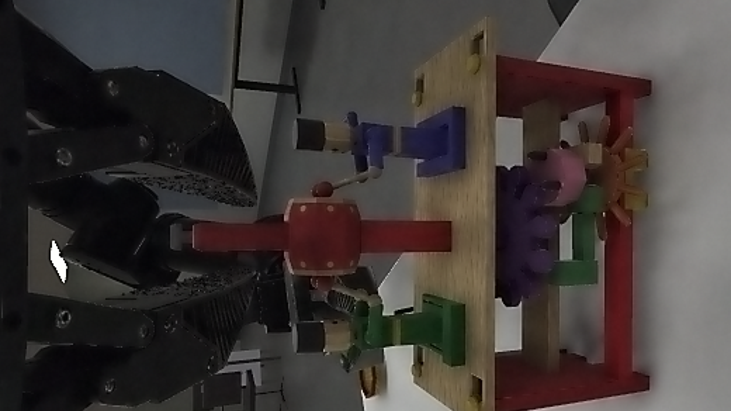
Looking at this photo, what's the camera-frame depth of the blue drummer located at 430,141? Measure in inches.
10 in.
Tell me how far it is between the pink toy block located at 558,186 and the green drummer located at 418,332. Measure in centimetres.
10 cm.
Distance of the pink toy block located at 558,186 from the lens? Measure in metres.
0.23 m.
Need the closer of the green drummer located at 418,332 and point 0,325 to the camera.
Point 0,325.
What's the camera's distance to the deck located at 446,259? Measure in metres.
0.25 m.
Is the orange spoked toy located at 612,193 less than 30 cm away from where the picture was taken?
Yes.
